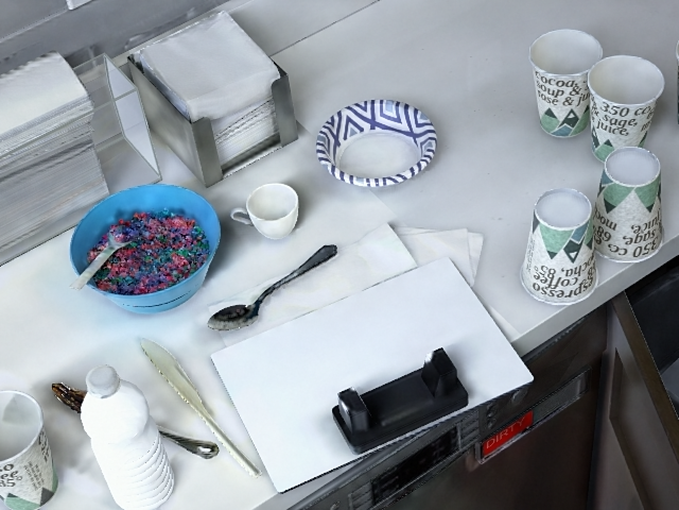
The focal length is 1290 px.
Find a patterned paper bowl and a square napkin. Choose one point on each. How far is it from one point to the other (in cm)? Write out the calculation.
Patterned paper bowl: at (366, 152), depth ≈ 164.4 cm
Square napkin: at (224, 68), depth ≈ 158.6 cm
Offset across the image ≈ 20.1 cm
Depth offset = 164.4 − 158.6 = 5.8 cm
Total distance = √(offset across the image² + depth offset²) = √(20.1² + 5.8²) = 20.9 cm
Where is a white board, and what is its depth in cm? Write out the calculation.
Pixel: (298, 435)
Edges: (244, 425), (490, 316)
Apparent size = √((490 − 244)² + (425 − 316)²) = 269 px
Physical size ≈ 30.0 cm
Depth = focal length × physical size / apparent size = 1290 × 30.0 / 269 = 143.9 cm
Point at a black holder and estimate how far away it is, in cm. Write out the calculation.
Pixel: (367, 430)
Edges: (338, 428), (457, 375)
Apparent size = √((457 − 338)² + (428 − 375)²) = 130 px
Physical size ≈ 13.5 cm
Depth = focal length × physical size / apparent size = 1290 × 13.5 / 130 = 134.0 cm
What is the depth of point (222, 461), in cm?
136.0
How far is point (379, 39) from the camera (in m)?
1.79
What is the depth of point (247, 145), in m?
1.66
